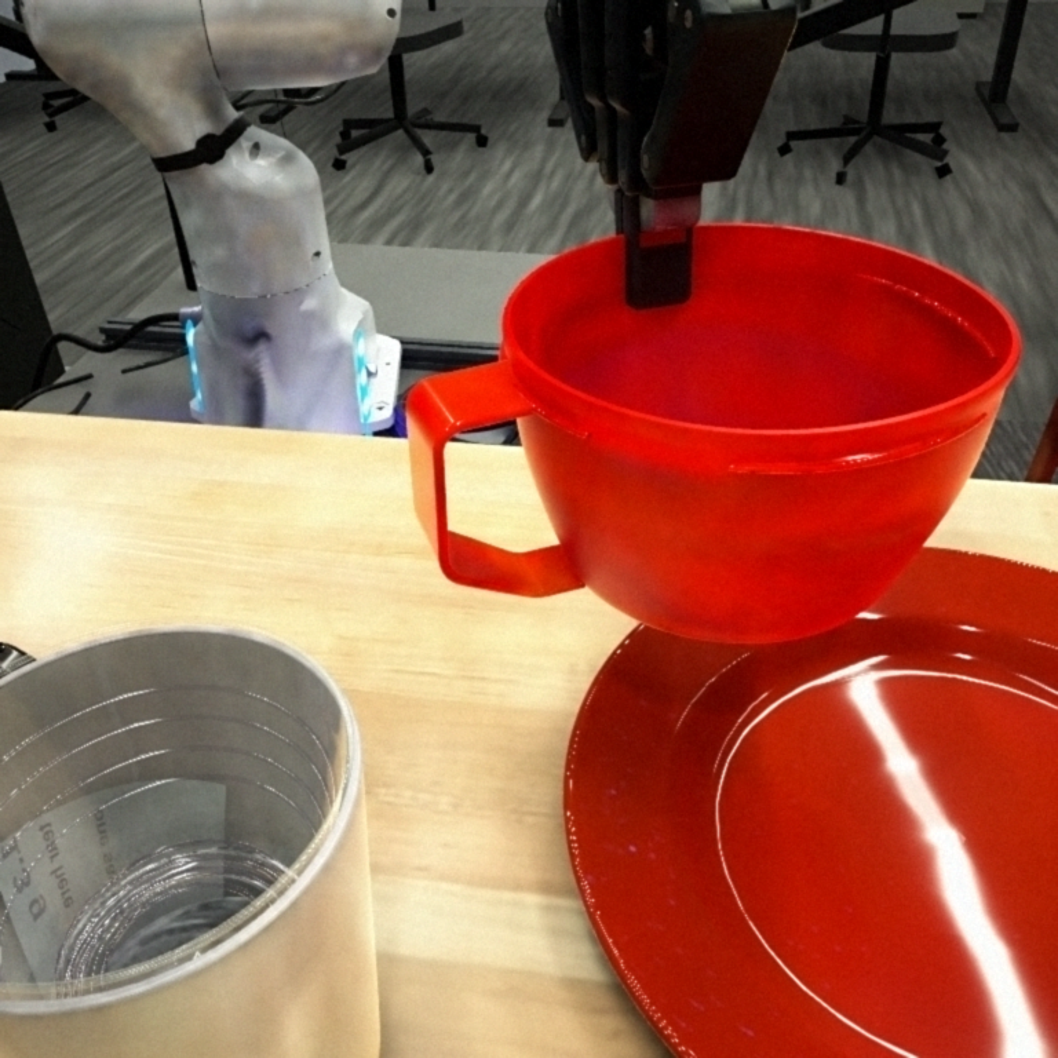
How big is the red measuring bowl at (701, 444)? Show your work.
Physical size ≈ 13.1 cm
Edge pixels: (468, 368), (965, 482)
Size in the image = √((965 - 468)² + (482 - 368)²) = 510 px
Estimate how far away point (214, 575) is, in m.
0.46
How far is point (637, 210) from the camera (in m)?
0.33
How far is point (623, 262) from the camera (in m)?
0.34
